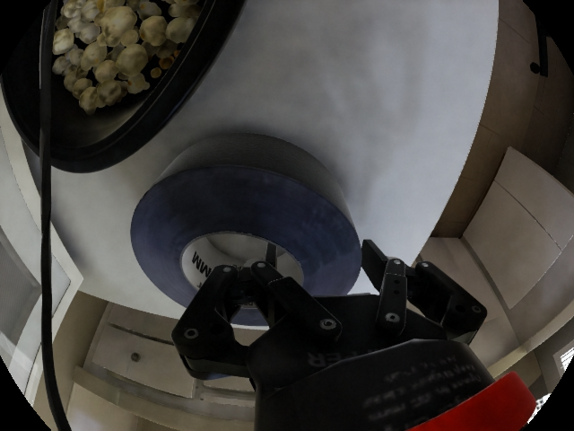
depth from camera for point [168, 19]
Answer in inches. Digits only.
2.9
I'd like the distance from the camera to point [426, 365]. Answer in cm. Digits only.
3.1
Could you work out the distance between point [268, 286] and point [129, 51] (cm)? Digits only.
13.6
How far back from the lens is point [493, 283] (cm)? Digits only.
82.9
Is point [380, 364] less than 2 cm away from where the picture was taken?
No
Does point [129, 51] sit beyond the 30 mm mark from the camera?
Yes
